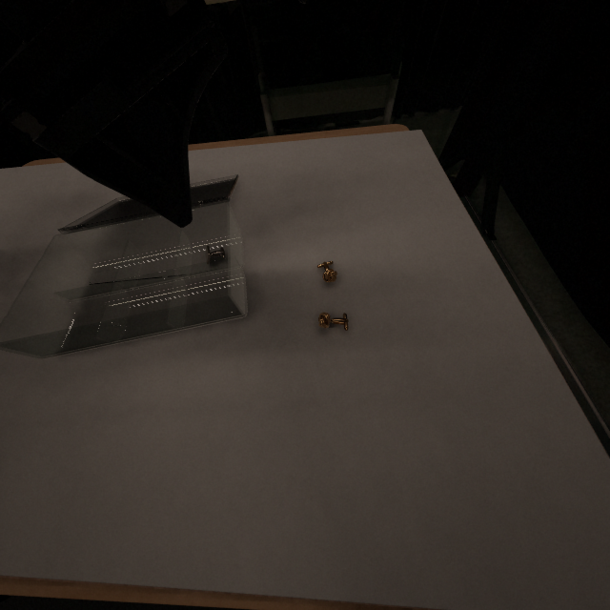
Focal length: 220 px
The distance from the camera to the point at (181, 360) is 188 mm.
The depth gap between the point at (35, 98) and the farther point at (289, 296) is 121 mm.
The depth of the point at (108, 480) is 149 mm.
